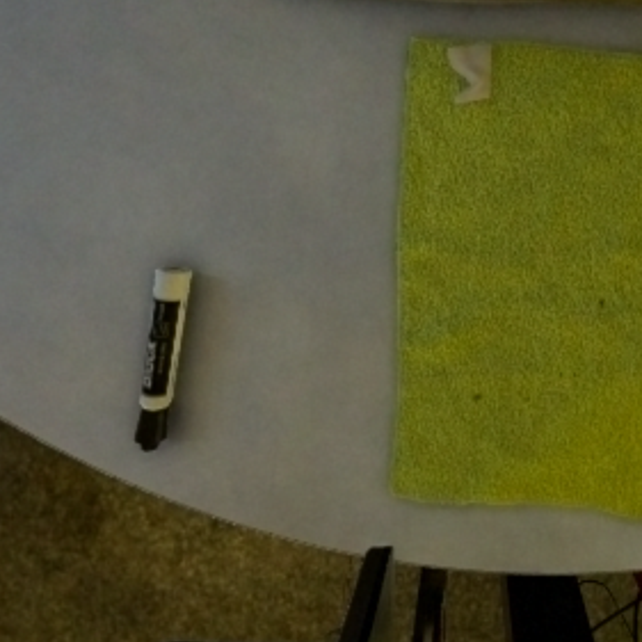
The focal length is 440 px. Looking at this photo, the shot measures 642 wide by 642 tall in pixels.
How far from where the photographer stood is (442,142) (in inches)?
10.05

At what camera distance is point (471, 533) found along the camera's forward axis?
1.092 feet

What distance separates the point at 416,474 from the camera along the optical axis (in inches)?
12.81

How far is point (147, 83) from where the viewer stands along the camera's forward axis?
309mm

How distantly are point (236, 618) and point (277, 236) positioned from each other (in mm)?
1352

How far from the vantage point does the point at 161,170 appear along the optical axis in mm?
323

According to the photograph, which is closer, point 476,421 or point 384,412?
point 476,421

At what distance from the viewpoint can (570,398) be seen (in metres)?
0.278

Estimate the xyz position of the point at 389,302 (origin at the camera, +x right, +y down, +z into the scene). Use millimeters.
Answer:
(51, -14, 301)

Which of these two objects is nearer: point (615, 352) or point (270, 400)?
point (615, 352)

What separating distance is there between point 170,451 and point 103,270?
0.427 feet

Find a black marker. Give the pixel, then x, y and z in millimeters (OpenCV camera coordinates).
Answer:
[179,279], at (-75, -32, 324)

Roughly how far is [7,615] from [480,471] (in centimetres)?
160.0

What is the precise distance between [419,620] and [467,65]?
0.413 m

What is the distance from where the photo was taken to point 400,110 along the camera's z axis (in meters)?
0.261

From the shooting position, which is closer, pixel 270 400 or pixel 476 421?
pixel 476 421

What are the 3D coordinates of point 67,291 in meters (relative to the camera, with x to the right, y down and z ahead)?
(-0.147, -0.029, 0.367)

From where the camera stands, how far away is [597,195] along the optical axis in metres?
0.232
